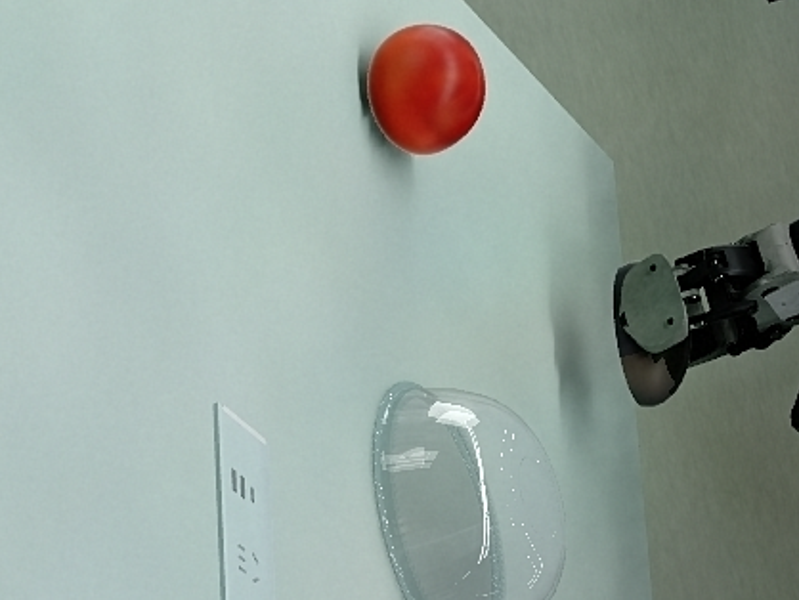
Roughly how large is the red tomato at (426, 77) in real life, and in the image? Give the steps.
True span ≈ 7.9 cm
Edges: (426, 22), (426, 154)
Span in pixels = 154 - 22 = 132 px
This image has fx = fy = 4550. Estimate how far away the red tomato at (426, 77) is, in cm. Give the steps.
Depth = focal length × true span / span in pixels = 4550 × 7.9 / 132 = 272.3 cm
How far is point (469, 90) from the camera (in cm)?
270.7
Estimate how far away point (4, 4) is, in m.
2.293
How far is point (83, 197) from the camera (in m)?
2.321
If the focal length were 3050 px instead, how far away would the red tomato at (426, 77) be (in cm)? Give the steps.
Depth = focal length × true span / span in pixels = 3050 × 7.9 / 132 = 182.5 cm
